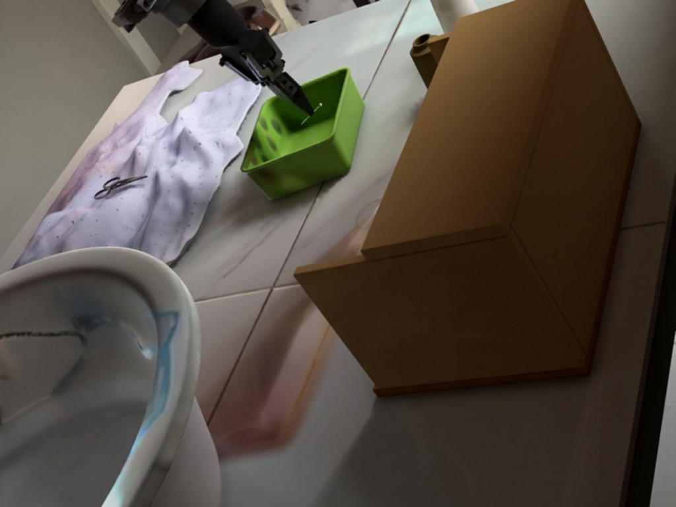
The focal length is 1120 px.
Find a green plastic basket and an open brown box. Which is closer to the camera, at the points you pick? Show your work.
Green plastic basket: at (278, 170), depth ≈ 124.9 cm
Open brown box: at (441, 298), depth ≈ 82.3 cm
Compare the depths: 82.3 < 124.9
Closer: open brown box
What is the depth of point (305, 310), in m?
1.091
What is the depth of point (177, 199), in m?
1.382
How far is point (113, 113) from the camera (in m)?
1.758
